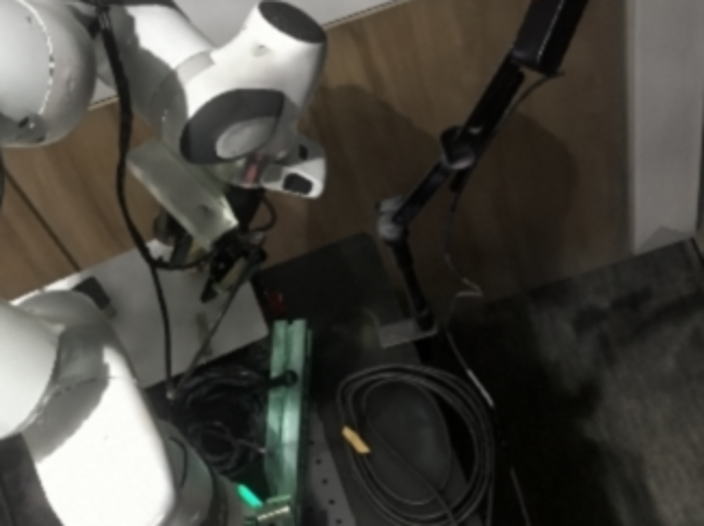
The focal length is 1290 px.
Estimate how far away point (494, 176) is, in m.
2.148
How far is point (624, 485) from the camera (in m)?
2.279
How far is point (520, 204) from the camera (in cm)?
223.8
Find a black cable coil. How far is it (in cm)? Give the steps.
Position in the image: (488, 457)
Edge pixels: (363, 496), (495, 476)
Span in the image = √((495 − 363)² + (496 − 476)²) = 134 px
True span ≈ 14.6 cm
Distance from the camera = focal length × true span ÷ span in the image = 1290 × 14.6 ÷ 134 = 140.6 cm
